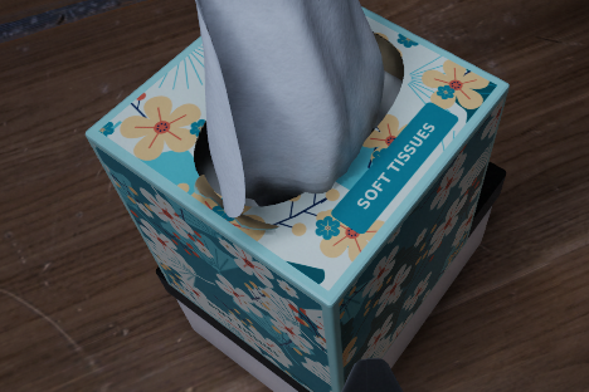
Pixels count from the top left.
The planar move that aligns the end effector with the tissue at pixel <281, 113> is 2.5 cm to the left and 0.3 cm up.
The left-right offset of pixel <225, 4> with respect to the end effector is 3.7 cm to the left.
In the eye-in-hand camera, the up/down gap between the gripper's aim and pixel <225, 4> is 3.7 cm up.
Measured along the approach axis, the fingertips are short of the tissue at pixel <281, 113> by 10.9 cm.
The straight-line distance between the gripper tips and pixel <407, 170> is 13.5 cm.
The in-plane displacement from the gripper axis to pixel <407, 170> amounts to 1.4 cm to the right and 2.7 cm down.
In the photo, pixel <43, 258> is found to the left of the gripper.
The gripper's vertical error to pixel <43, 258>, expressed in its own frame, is 17.4 cm down.
